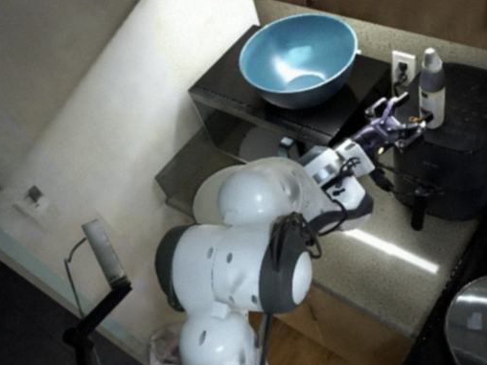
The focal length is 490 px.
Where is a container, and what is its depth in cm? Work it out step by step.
Location: (429, 79)
Endpoints: (419, 88), (444, 89)
Size in the image = √((444 − 419)² + (89 − 88)²) = 25 px
Physical size ≈ 5.1 cm
Depth = focal length × physical size / size in the image = 490 × 5.1 / 25 = 100.0 cm
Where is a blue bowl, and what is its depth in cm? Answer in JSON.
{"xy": [300, 59], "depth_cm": 135.1}
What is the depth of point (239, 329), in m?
0.620
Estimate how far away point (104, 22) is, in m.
1.156
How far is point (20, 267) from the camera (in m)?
1.231
